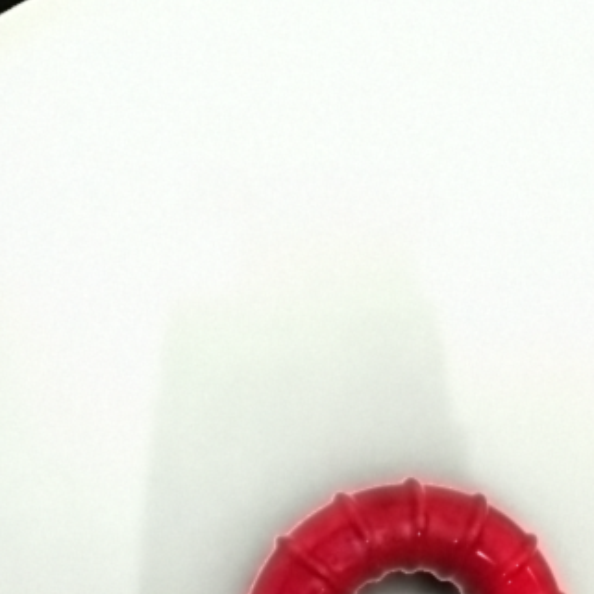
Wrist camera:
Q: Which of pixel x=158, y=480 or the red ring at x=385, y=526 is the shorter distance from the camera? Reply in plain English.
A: The closer one is the red ring at x=385, y=526.
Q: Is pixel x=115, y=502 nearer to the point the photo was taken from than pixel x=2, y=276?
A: yes
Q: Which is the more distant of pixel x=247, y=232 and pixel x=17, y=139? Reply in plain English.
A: Pixel x=17, y=139 is more distant.
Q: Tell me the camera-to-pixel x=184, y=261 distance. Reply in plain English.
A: The camera is 0.206 meters from pixel x=184, y=261.
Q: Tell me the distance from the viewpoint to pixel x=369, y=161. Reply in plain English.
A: I'd estimate 0.236 meters.
